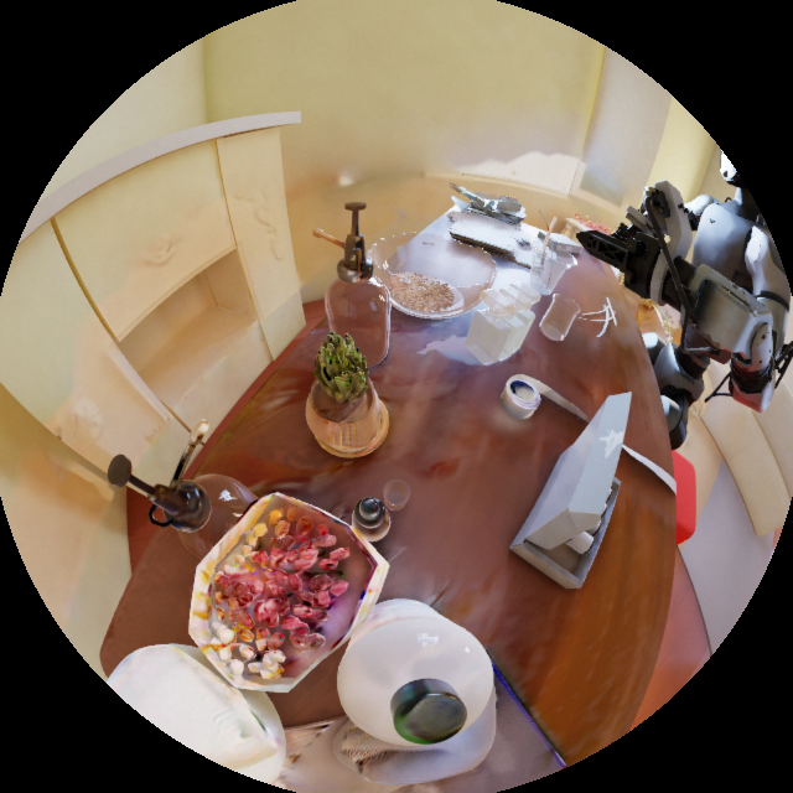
- Give me the width of the potted green succulent @ (338,415), please.
Options: 9 centimetres | 4 centimetres | 3 centimetres | 6 centimetres
- 6 centimetres
- How far does the white plastic bottle @ (367,682) lie from the point of view of this shot?
Options: 27 centimetres | 11 centimetres | 7 centimetres | 17 centimetres
- 7 centimetres
